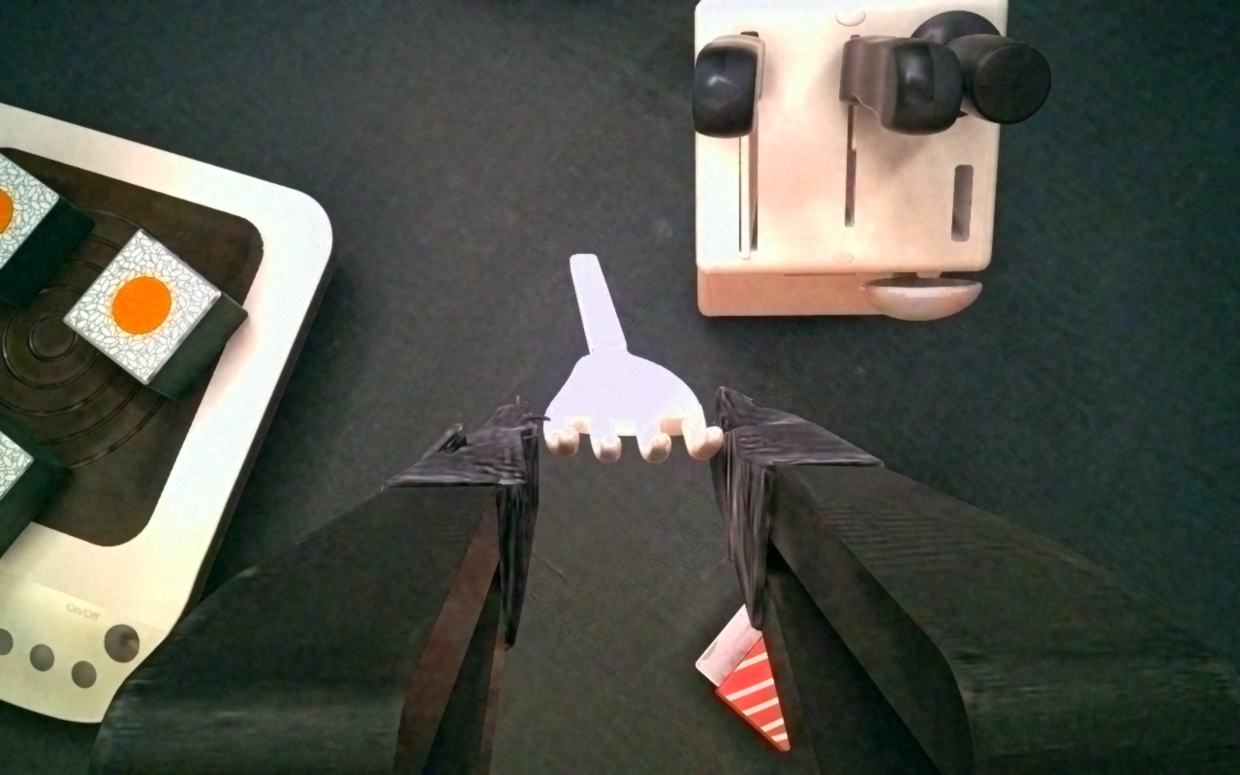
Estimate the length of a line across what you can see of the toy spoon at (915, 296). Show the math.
True size ≈ 2.8 cm
Opposite edges: (863, 296), (977, 296)
Size in pixels = 977 − 863 = 114 px
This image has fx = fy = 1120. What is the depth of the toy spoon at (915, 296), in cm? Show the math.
Depth = focal length × true size / size in pixels = 1120 × 2.8 / 114 = 27.5 cm
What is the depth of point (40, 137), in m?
0.382
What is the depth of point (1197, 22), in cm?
39.2
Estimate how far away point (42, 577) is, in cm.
34.3
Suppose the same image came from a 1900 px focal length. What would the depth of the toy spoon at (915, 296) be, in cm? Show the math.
Depth = focal length × true size / size in pixels = 1900 × 2.8 / 114 = 46.7 cm
